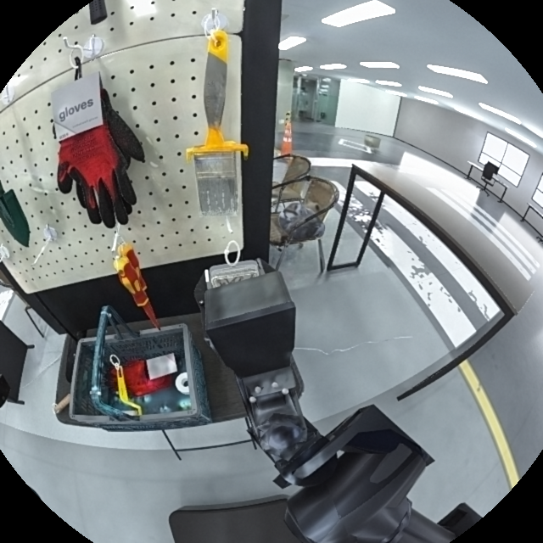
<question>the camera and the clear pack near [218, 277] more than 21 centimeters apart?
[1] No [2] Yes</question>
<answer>2</answer>
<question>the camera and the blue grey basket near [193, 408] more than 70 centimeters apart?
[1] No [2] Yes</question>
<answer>1</answer>
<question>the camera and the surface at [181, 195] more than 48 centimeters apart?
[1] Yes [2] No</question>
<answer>2</answer>
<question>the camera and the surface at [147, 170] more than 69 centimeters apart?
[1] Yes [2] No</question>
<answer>2</answer>
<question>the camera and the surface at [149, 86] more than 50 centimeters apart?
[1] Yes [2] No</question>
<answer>2</answer>
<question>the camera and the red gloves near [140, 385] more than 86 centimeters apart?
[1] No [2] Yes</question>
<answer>1</answer>
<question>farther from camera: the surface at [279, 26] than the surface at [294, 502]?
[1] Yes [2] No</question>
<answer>1</answer>
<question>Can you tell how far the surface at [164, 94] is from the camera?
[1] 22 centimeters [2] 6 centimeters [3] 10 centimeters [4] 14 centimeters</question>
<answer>1</answer>
